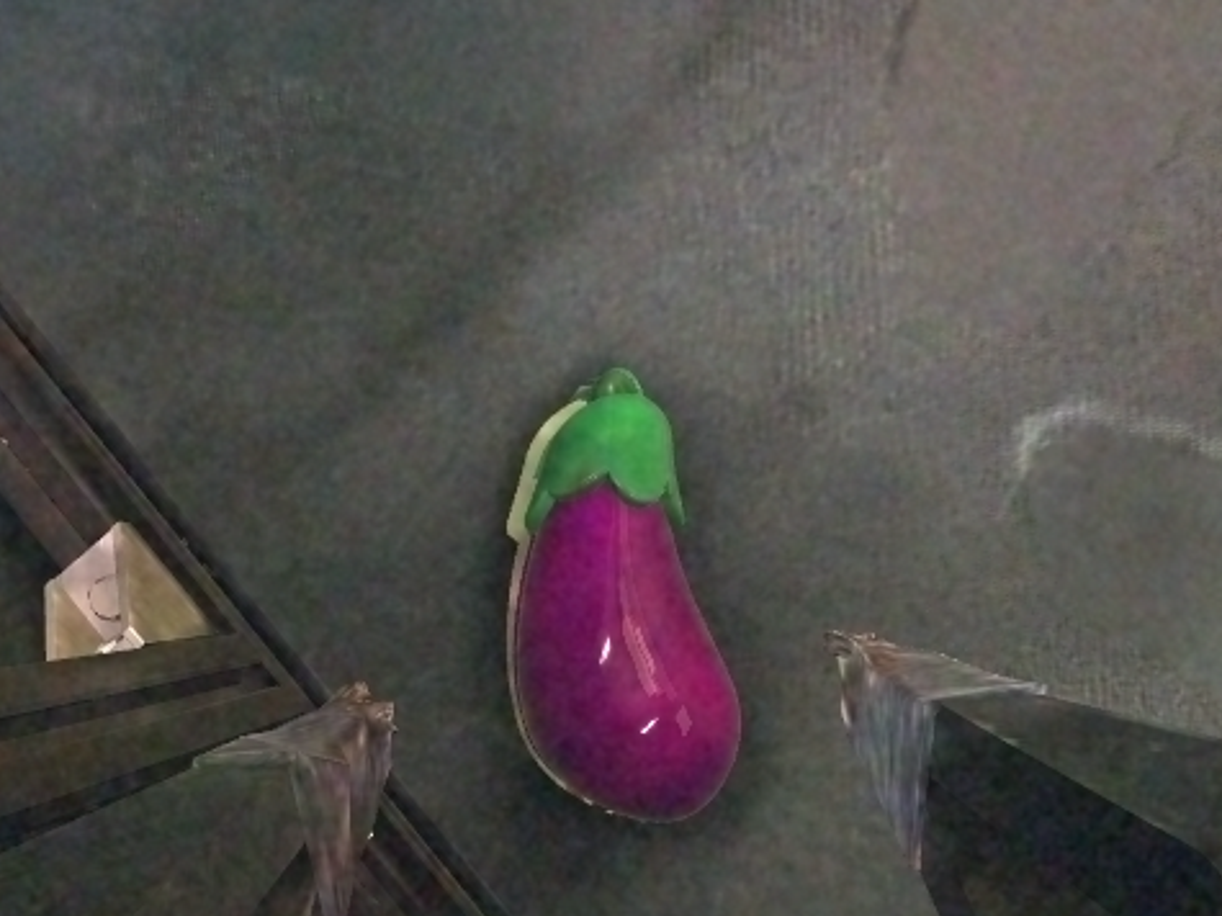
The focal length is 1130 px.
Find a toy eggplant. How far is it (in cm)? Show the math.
Position in the image: (598, 623)
Edge pixels: (553, 414), (654, 822)
Size in the image = sqrt((654 - 553)^2 + (822 - 414)^2) = 420 px
Physical size ≈ 7.8 cm
Depth = focal length * physical size / size in the image = 1130 * 7.8 / 420 = 21.0 cm
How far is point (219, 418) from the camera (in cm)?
23.1
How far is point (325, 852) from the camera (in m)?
0.12
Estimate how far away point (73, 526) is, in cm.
21.6
